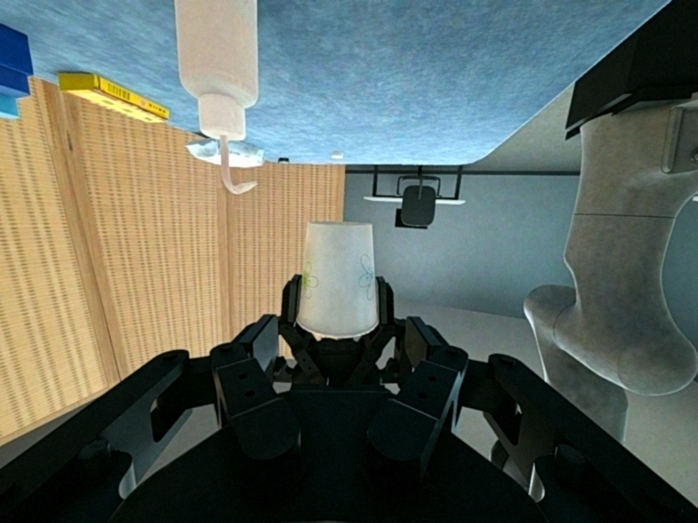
Is the white paper cup at [352, 288] nearer to the camera than the spot at pixel [390, 105], or the other way round? Reply in plain English.
Answer: That would be the white paper cup at [352, 288].
How far away from the viewer does the yellow box at [112, 99] sit? Reply in plain English.
Answer: Roughly 360 mm from the viewpoint.
Which is closer to the camera if you compare the spot at pixel [222, 79] and the light blue block at [7, 111]? Reply in plain English.
Answer: The nearer one is the spot at pixel [222, 79].
